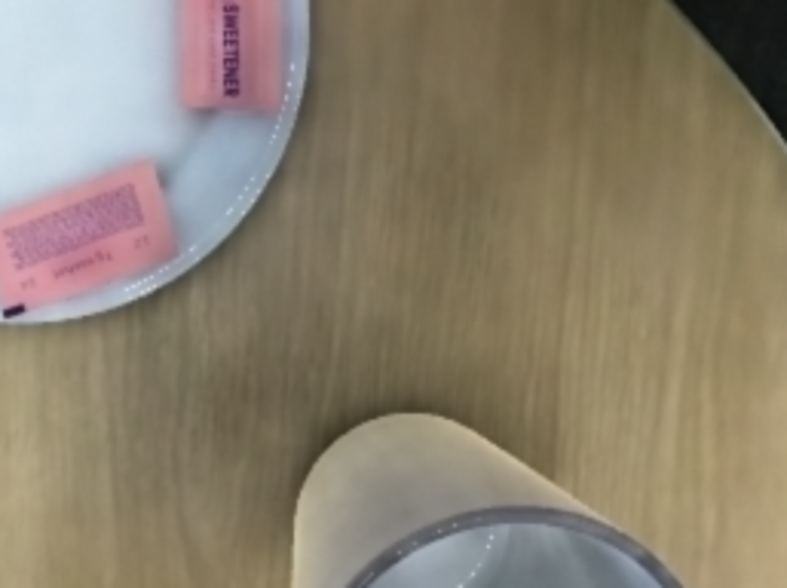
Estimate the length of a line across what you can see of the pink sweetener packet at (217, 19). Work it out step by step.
Physical size ~ 3.3 cm
Edges: (180, 19), (281, 19)
Size in pixels = 281 - 180 = 101 px
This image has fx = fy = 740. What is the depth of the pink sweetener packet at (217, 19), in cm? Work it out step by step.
Depth = focal length * physical size / size in pixels = 740 * 3.3 / 101 = 24.2 cm
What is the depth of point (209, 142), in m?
0.242
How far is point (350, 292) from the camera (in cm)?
26.0
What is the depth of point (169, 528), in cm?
26.6
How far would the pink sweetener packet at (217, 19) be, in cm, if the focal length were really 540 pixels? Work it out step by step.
Depth = focal length * physical size / size in pixels = 540 * 3.3 / 101 = 17.6 cm
